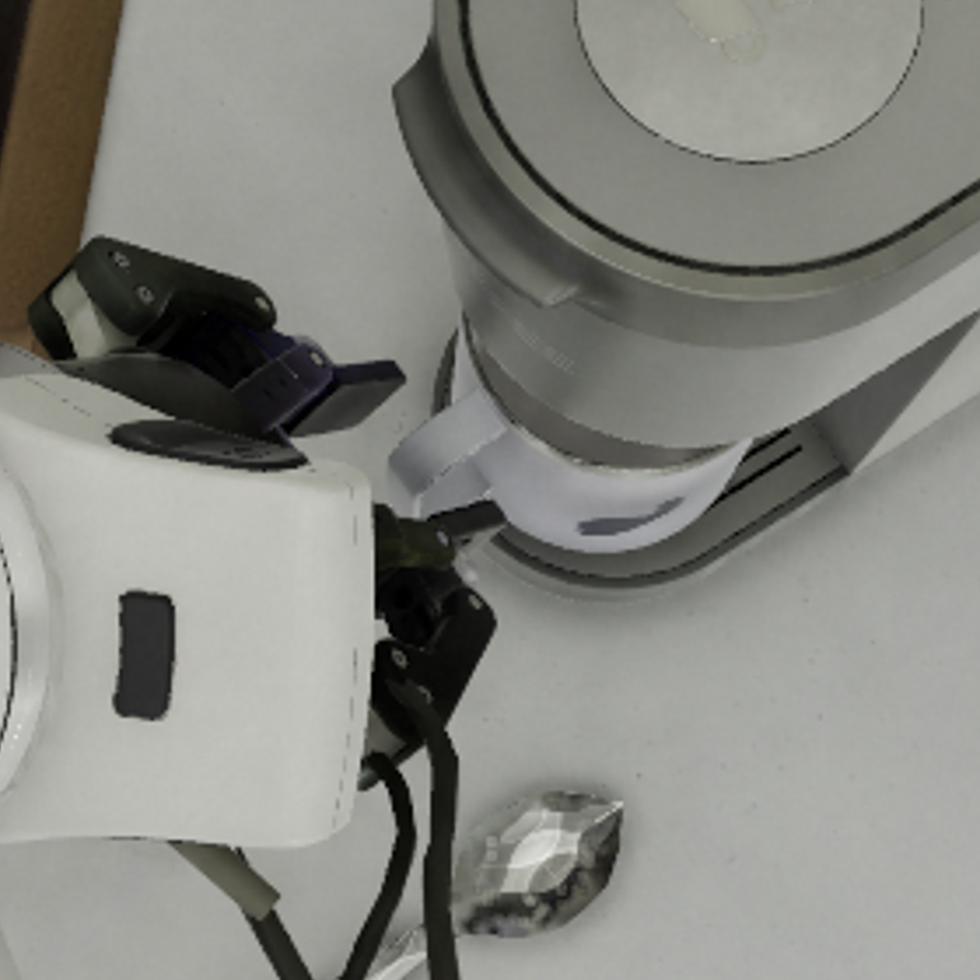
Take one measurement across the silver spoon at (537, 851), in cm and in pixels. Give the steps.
Actual size ≈ 4.0 cm
Edges: (537, 794), (537, 933)
Apparent size = 933 - 794 = 139 px
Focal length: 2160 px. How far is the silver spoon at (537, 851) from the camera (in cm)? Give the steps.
Distance from the camera = focal length * actual size / apparent size = 2160 * 4.0 / 139 = 62.2 cm
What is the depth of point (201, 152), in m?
0.699
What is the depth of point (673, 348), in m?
0.403
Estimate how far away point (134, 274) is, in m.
0.489
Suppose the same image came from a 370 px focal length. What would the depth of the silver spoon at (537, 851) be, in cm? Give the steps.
Distance from the camera = focal length * actual size / apparent size = 370 * 4.0 / 139 = 10.6 cm
